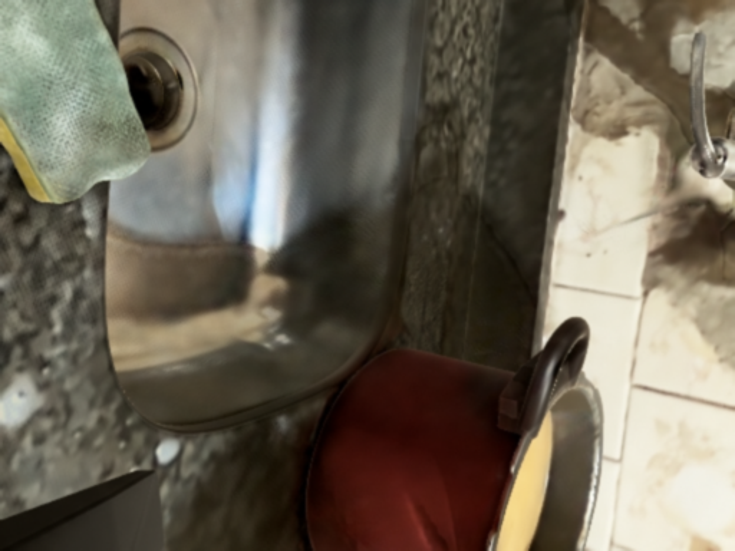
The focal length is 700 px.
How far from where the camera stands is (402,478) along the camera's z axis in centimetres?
49.1

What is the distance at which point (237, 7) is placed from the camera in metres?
0.62

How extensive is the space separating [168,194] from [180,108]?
2.95 inches

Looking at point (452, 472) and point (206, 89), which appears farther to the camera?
point (206, 89)

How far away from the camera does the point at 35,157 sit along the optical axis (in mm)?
314

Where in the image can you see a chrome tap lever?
(705, 145)

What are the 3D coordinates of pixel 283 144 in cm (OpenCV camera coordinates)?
(-8.0, -12.5, 66.4)

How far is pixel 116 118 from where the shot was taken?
1.126 ft

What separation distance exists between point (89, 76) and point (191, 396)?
257 millimetres

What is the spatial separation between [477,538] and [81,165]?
327mm

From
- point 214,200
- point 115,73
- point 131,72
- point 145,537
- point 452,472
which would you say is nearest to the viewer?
point 145,537

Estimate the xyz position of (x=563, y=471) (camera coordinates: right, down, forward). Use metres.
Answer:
(0.177, 0.177, 0.630)

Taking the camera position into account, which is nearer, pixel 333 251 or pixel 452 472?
pixel 452 472

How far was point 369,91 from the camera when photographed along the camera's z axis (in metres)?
0.62

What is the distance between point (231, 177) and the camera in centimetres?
64.6

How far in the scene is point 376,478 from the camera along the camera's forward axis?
502mm

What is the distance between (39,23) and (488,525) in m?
0.38

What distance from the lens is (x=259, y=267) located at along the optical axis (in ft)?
2.20
